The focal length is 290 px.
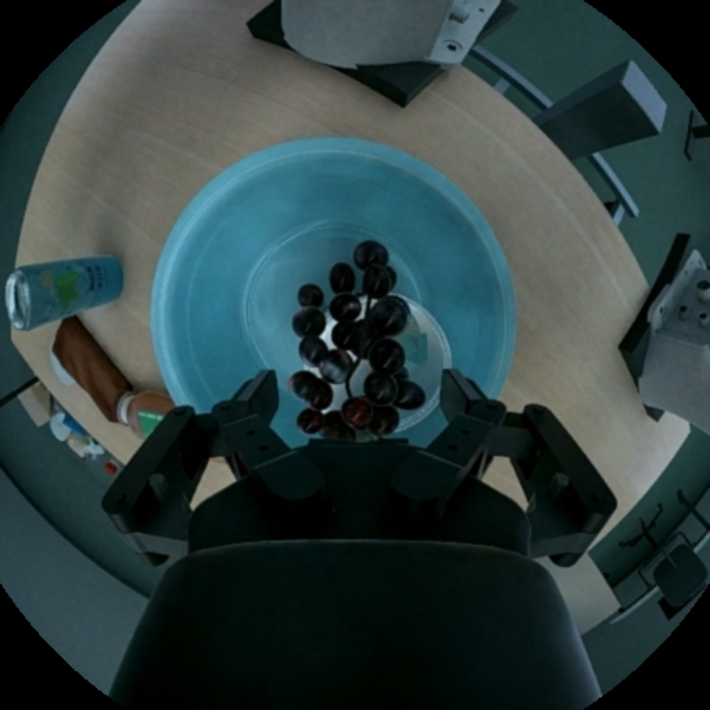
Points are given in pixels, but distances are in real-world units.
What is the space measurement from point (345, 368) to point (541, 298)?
199 mm

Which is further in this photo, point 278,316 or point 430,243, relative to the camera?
point 278,316

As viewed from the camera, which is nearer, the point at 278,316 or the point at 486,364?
the point at 486,364

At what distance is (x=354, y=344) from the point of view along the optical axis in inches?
5.91

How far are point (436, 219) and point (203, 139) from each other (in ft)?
0.702

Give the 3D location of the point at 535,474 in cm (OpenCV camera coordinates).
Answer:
(6.0, 4.0, 7.8)

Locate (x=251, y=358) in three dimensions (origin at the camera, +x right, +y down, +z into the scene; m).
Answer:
(-0.088, 0.003, 0.236)

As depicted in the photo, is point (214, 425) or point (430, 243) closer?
point (214, 425)

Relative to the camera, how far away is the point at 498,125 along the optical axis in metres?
0.176

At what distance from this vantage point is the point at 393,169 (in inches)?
4.97

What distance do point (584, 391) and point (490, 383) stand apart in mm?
205

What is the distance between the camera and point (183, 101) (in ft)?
0.541

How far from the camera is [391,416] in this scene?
161 millimetres

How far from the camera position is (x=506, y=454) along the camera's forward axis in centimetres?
9.8

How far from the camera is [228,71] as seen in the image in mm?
157

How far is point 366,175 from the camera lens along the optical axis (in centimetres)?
14.0

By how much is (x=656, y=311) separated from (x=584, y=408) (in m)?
0.146
